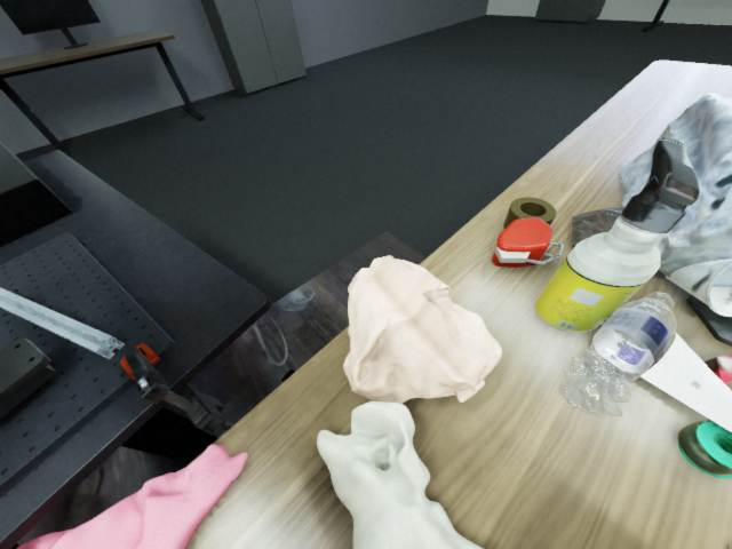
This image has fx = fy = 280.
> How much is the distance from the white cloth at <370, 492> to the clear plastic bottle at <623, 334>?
about 352 mm
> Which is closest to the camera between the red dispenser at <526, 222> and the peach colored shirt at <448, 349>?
the peach colored shirt
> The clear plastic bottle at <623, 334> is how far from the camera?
about 345 mm
